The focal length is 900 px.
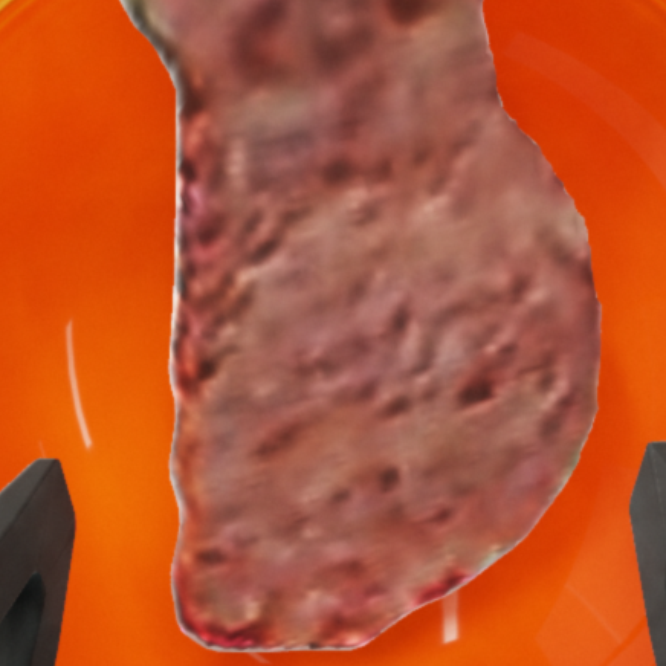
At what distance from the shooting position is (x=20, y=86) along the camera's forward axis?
13.6 centimetres

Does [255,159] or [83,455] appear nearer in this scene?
[255,159]

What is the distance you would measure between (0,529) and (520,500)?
0.262 ft

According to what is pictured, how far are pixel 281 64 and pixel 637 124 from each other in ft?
0.210

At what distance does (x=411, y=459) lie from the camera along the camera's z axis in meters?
0.139

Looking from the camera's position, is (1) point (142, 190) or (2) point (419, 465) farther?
(1) point (142, 190)

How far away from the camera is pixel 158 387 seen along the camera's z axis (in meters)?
0.174

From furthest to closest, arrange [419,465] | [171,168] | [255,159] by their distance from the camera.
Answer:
[171,168] → [419,465] → [255,159]

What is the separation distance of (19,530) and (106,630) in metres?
0.064

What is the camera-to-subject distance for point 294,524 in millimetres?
144

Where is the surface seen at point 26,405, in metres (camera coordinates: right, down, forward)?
(-0.055, 0.013, 0.162)

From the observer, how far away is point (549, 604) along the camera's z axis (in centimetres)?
16.7

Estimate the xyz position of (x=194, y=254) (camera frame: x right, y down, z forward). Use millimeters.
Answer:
(-19, -11, 124)

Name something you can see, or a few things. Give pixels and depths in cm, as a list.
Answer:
- meat slab (344, 182): 12.0 cm

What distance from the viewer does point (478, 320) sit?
130 mm

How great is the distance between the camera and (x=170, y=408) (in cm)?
17.5

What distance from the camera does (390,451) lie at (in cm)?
13.8

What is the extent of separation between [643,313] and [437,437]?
4.9 centimetres
